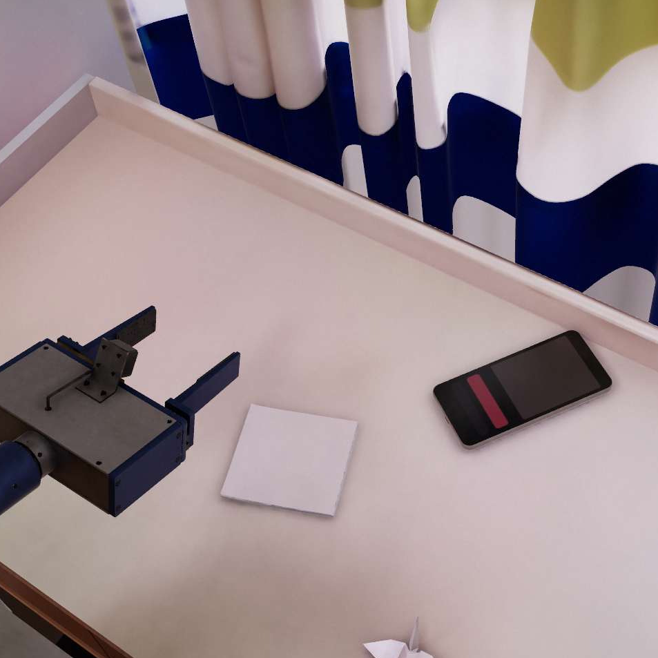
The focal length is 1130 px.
[request] Check the photo: how much farther is pixel (557,126) than the white paper crane seen at (395,649)?
[a] 153 mm
[b] 633 mm
[c] 394 mm
[d] 245 mm
[reply] a
[request] Check the photo: how much farther is pixel (496,16) than pixel (585,8)?
[a] 660 mm
[b] 209 mm
[c] 371 mm
[reply] b
[request] Check the photo: how much farther is the black phone seen at (471,417) than pixel (159,421)?
[a] 78 mm
[b] 38 mm
[c] 161 mm
[reply] c
[request] So how far away from us is pixel (582,393) in this picture?
[a] 3287 mm
[b] 1850 mm
[c] 5841 mm
[d] 1041 mm
[reply] d
[request] Report the depth value at pixel (126,391).
[a] 2591 mm
[b] 1529 mm
[c] 902 mm
[d] 532 mm
[reply] c
[request] Compute the depth of pixel (583,117) in camera coordinates.
[a] 1839 mm
[b] 1049 mm
[c] 3221 mm
[d] 599 mm
[reply] b
[request] distance from the white paper crane seen at (395,649) to the black phone seen at (471,417)?
[a] 56 mm
[b] 230 mm
[c] 113 mm
[reply] b
